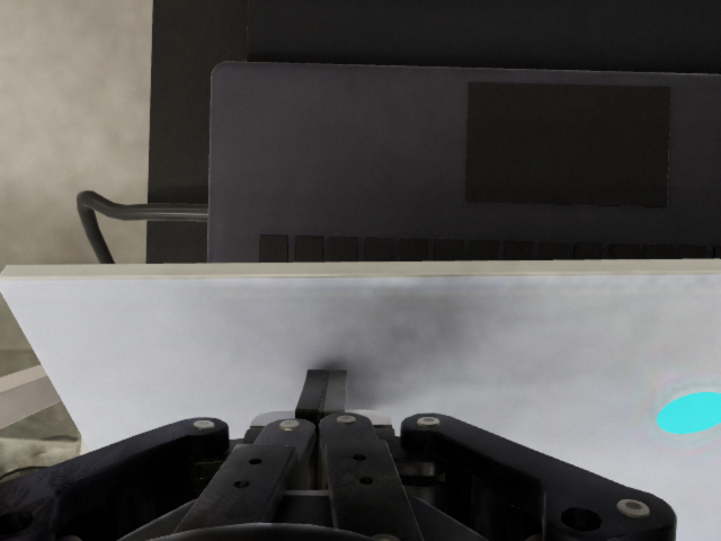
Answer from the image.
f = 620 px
Does the spot at x=204, y=55 appear on the right-hand side relative to the gripper?
no

How long is a straight line from the fingertips to the spot at x=336, y=253 in centimetres? Answer in a sentence.
The distance separating the spot at x=336, y=253 from the fingertips is 15.4 cm.

Could you work out how far sideways the hand must move to line up with the spot at x=648, y=41 in centimetres? Answer in a sentence.
Centering the tool tip on the spot at x=648, y=41 calls for a sideways translation of 17.9 cm to the right.

In this picture, how far from the camera is the spot at x=648, y=41 in centimetres? Answer in a sentence.
The estimated depth of the spot at x=648, y=41 from the camera is 36.5 cm.

Using the camera on the wrist, should the hand be nudged up or down to point right at the spot at x=204, y=55? Answer in a sentence.
Per the wrist feed, pointing the jaws at the spot at x=204, y=55 needs a move up.

In gripper-forward terms, how far away is the spot at x=204, y=55 from the tips in centimetres? Answer in a sentence.
The forward distance from the fingertips along the approach axis to the spot at x=204, y=55 is 29.3 cm.

